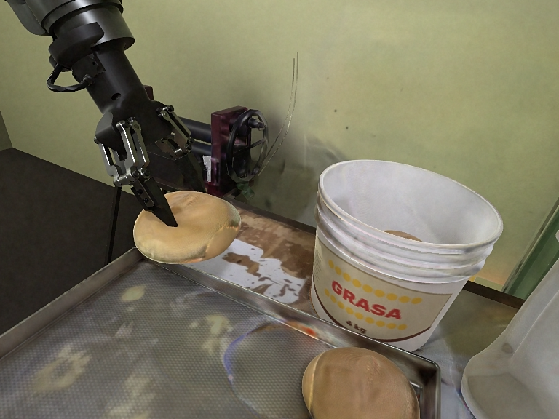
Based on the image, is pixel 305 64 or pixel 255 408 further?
pixel 305 64

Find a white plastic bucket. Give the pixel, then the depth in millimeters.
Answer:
[407, 289], 337 millimeters

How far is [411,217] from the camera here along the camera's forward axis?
0.496 metres

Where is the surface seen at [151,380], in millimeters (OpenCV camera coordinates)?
(-140, 188, 350)

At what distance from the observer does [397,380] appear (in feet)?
1.032

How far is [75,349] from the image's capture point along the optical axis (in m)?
0.373

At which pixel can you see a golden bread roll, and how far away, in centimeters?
(219, 230), 35.0 centimeters

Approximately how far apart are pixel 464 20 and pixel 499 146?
0.517 meters

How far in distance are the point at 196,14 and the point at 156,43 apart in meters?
0.346

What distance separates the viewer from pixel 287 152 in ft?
5.911

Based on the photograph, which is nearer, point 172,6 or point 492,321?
point 492,321

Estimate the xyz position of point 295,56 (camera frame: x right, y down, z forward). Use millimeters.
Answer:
(77, -749, 1561)

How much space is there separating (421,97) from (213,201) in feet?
4.300

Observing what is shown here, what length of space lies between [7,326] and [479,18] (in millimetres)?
2379

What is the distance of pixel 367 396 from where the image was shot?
299 mm

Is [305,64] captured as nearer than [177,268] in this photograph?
No

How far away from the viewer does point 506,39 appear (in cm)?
117.8

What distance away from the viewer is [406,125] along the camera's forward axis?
1457mm

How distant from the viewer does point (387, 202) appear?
0.504 meters
